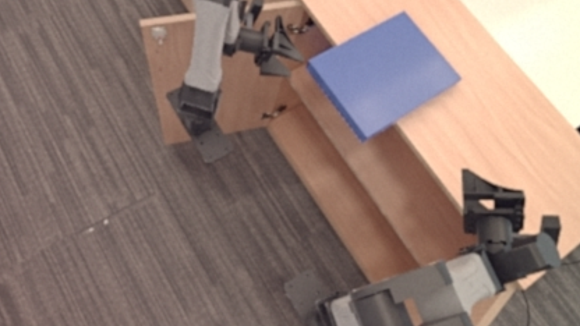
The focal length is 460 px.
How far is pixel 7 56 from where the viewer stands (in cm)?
193.6

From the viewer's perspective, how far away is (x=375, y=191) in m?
1.512

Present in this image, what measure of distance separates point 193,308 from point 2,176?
0.922 metres

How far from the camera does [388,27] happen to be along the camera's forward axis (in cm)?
118.1

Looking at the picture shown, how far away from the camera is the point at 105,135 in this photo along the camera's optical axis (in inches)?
74.69

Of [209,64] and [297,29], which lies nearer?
[209,64]

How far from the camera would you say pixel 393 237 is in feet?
6.226

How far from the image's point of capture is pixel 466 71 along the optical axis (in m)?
1.223

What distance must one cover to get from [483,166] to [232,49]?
66.1cm

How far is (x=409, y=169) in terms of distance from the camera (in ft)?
5.118

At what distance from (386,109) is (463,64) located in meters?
0.295

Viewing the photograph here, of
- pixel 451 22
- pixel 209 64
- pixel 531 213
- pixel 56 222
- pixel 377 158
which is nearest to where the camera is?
pixel 209 64

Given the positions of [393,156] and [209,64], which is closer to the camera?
[209,64]

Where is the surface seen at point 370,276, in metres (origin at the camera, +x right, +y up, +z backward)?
(0.314, -0.447, -1.855)

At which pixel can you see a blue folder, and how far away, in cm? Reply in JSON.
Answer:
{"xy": [386, 73], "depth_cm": 113.3}

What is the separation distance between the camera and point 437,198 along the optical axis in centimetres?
154.2

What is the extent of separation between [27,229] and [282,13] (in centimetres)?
128.5

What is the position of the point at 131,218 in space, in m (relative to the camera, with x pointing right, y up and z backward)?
(-0.631, -0.218, -1.806)
